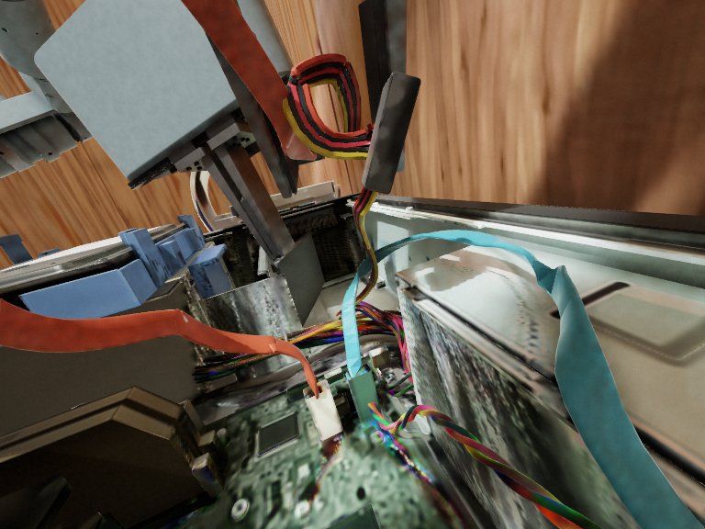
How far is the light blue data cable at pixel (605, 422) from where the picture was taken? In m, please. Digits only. 0.037
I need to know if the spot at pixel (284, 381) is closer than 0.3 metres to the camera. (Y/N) Y.
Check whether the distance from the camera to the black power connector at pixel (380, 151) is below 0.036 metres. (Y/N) N.
